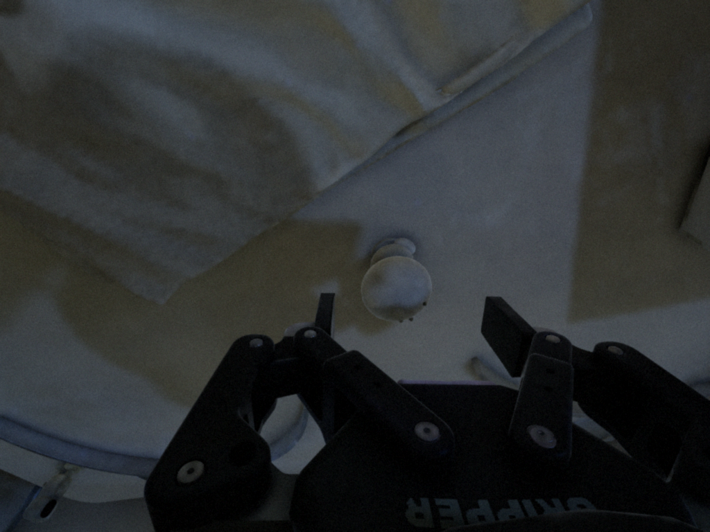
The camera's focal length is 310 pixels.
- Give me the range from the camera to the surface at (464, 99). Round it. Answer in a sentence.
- The surface at (464, 99) sits 14 cm from the camera.
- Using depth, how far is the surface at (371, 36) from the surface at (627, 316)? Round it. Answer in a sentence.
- The Euclidean distance from the surface at (371, 36) to the surface at (627, 316) measures 34 cm.
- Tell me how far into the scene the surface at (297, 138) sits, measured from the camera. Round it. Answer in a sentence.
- The surface at (297, 138) has a depth from the camera of 13 cm.
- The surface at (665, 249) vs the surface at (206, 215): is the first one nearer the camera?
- no
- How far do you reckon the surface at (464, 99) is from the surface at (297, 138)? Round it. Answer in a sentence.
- The Euclidean distance from the surface at (464, 99) to the surface at (297, 138) measures 8 cm.
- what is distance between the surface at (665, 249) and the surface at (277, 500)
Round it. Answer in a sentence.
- The vector from the surface at (665, 249) to the surface at (277, 500) has a length of 33 cm.
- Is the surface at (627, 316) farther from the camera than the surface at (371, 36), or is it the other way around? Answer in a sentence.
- Of the surface at (627, 316) and the surface at (371, 36), the camera is farther from the surface at (627, 316).
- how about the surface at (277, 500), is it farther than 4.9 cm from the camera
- yes
